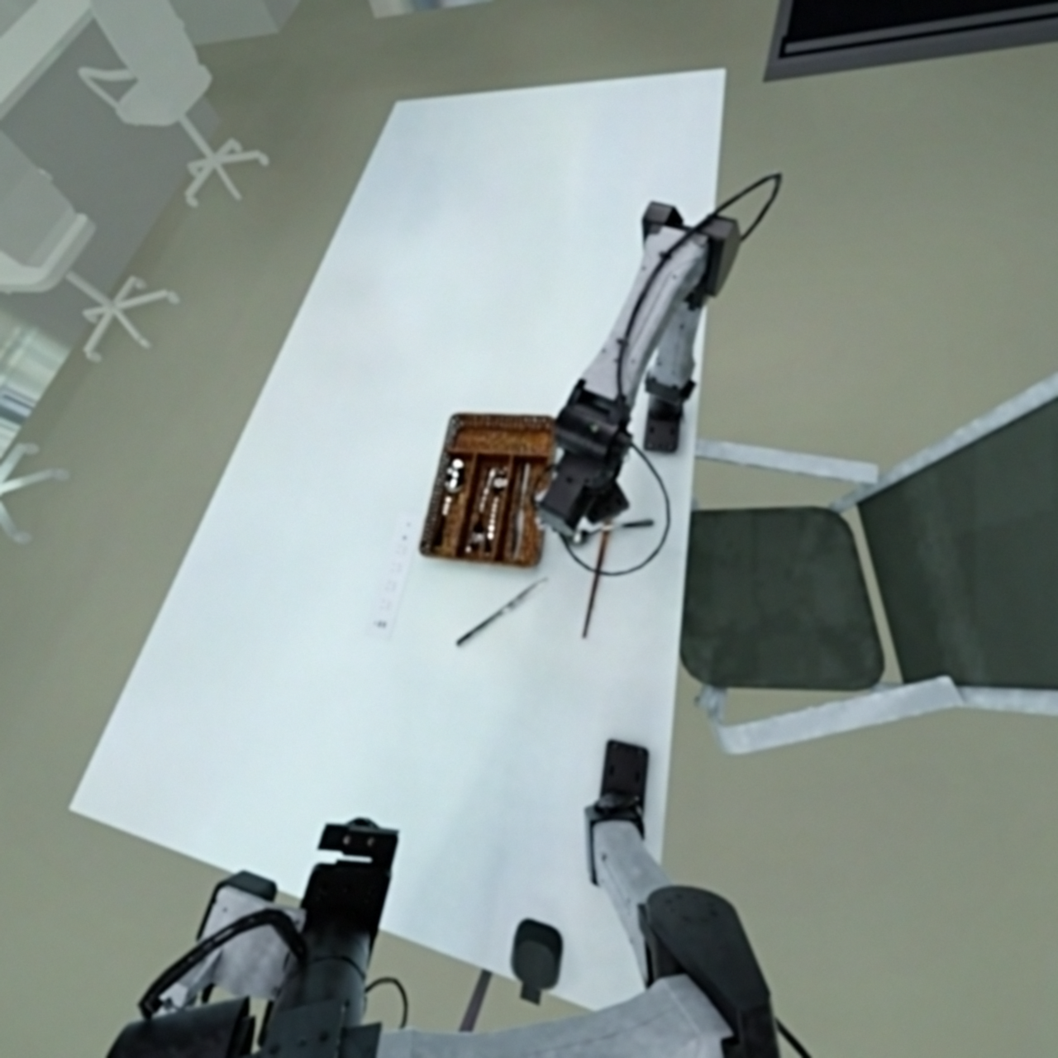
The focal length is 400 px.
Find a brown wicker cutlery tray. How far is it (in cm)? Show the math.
Position in the image: (470, 445)
Edge pixels: (478, 563), (499, 412)
Span in pixels = sqrt((499 - 478)^2 + (563 - 412)^2) = 152 px
Physical span ≈ 33.4 cm
Depth = focal length * physical span / span in pixels = 400 * 33.4 / 152 = 87.9 cm
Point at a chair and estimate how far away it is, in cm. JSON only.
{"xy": [965, 505], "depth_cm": 71.8}
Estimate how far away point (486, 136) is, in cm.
128.8
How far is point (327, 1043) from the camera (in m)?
0.199
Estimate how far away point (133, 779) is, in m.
0.786
